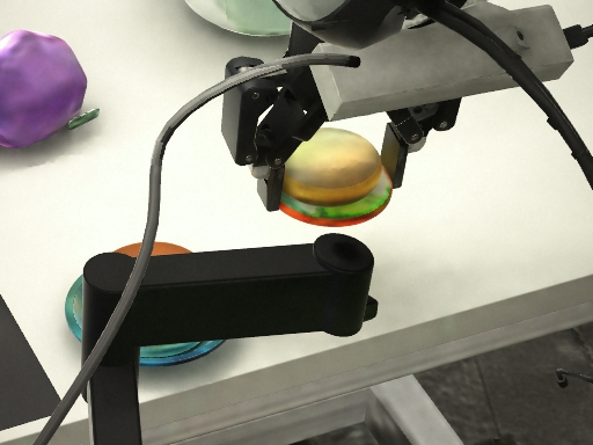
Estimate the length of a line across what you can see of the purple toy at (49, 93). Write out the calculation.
Actual size ≈ 6.5 cm
Opposite edges: (49, 34), (49, 137)
Apparent size = 137 - 34 = 103 px
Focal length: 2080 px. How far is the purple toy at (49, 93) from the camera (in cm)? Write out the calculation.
Depth = focal length × actual size / apparent size = 2080 × 6.5 / 103 = 131.3 cm
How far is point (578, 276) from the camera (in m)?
1.27
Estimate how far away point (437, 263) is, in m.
1.27
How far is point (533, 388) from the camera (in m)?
2.33
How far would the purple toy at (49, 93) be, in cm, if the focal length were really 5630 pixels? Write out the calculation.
Depth = focal length × actual size / apparent size = 5630 × 6.5 / 103 = 355.3 cm
